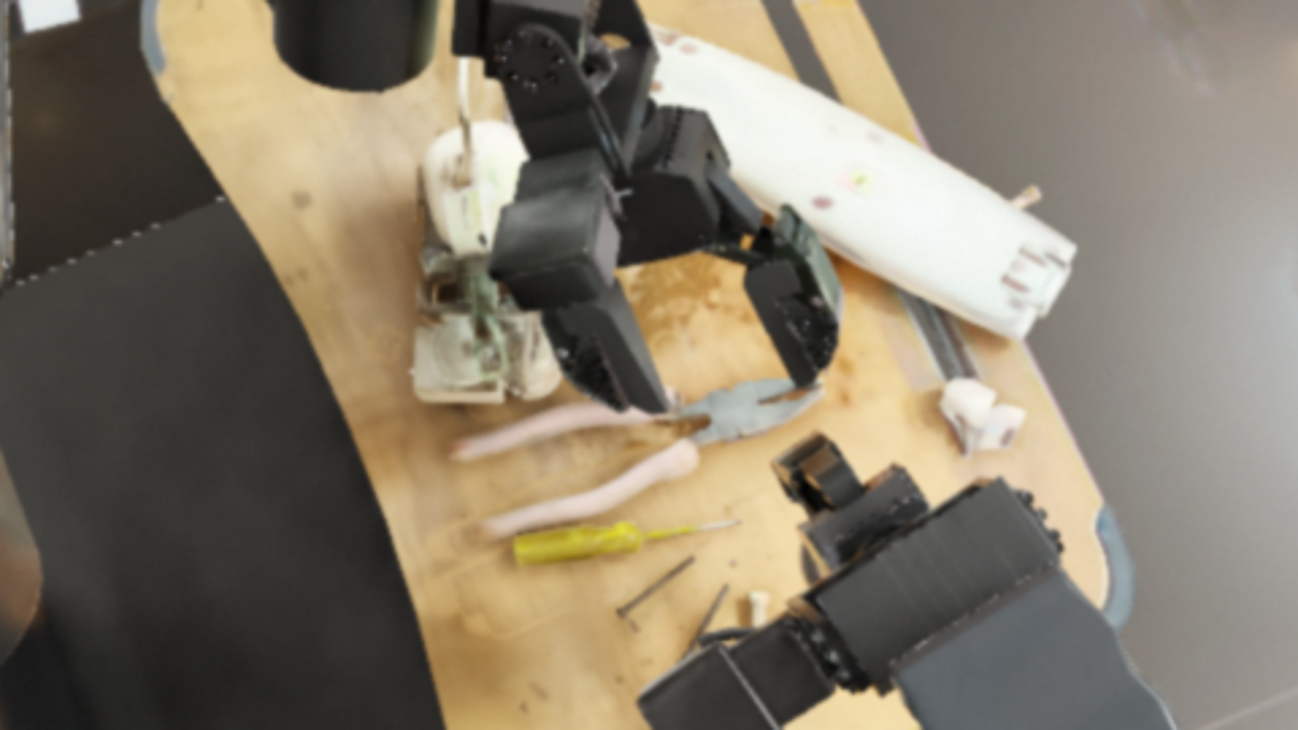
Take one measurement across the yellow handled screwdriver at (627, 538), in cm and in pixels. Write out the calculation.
True size ≈ 11.3 cm
Edges: (514, 551), (718, 528)
Apparent size = sqrt((718 - 514)^2 + (551 - 528)^2) = 205 px
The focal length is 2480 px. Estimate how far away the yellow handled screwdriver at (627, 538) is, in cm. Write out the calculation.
Distance = focal length * true size / apparent size = 2480 * 11.3 / 205 = 136.7 cm
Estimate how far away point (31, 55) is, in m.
2.00
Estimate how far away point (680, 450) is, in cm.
136.2
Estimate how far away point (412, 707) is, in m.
1.62
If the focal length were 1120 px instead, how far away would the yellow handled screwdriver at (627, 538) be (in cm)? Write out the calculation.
Distance = focal length * true size / apparent size = 1120 * 11.3 / 205 = 61.7 cm
